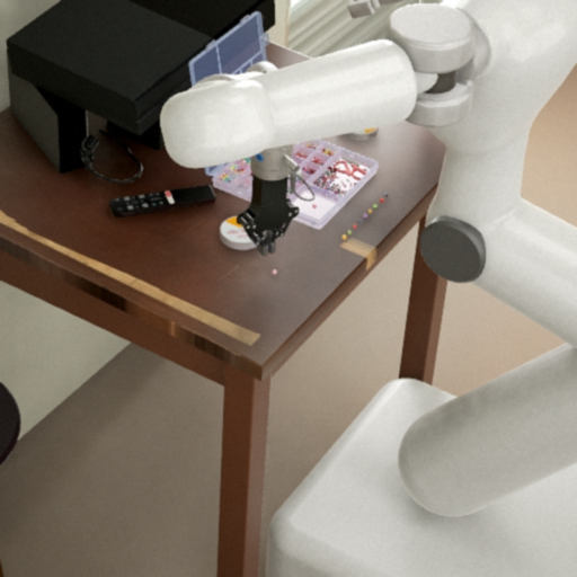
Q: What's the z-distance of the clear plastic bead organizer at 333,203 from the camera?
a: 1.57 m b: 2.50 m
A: b: 2.50 m
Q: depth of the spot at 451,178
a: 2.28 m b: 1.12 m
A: a: 2.28 m
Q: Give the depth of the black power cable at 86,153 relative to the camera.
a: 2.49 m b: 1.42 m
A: a: 2.49 m
